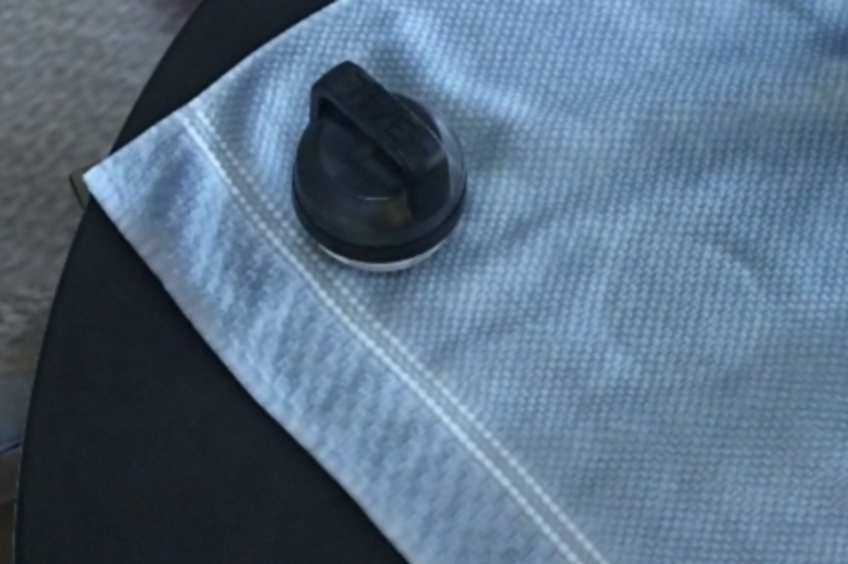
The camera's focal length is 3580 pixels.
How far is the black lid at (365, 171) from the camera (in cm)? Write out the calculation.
Real span ≈ 7.9 cm
Edges: (300, 136), (458, 221)
Span in pixels = √((458 − 300)² + (221 − 136)²) = 179 px
Depth = focal length × real span ÷ span in pixels = 3580 × 7.9 ÷ 179 = 158.0 cm
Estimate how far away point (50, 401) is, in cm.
156.1
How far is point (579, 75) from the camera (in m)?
1.652
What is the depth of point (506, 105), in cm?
163.9
